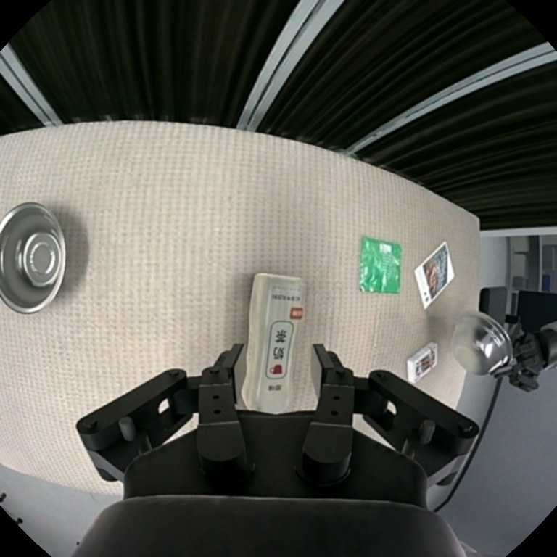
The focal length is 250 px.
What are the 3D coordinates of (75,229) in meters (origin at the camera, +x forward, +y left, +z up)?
(0.234, 0.256, 0.062)

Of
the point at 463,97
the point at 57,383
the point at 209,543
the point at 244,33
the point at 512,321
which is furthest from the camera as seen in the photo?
the point at 512,321

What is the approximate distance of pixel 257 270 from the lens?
12.65 inches

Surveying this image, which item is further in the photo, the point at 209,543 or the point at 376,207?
the point at 376,207

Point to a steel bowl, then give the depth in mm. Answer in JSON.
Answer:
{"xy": [476, 331], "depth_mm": 279}

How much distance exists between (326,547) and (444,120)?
1.060 metres

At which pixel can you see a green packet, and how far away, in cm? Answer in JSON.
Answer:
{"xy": [382, 265], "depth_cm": 38.7}

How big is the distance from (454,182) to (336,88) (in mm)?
691

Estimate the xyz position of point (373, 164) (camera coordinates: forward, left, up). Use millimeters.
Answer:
(1090, -479, 574)

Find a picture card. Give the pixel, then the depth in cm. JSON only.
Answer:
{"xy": [441, 269], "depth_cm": 46.1}

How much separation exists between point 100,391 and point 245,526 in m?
0.357

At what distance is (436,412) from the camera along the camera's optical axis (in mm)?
66

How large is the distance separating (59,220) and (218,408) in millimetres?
326

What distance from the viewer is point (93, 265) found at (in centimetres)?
24.6

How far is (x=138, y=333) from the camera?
0.271 m

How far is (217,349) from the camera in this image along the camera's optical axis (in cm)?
30.8

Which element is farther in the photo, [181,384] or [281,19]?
[281,19]

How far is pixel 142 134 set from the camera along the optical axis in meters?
0.255

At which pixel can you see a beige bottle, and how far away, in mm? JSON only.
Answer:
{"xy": [260, 384], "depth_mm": 272}

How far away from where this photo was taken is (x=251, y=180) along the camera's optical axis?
0.312 m

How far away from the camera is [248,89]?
44.3 cm
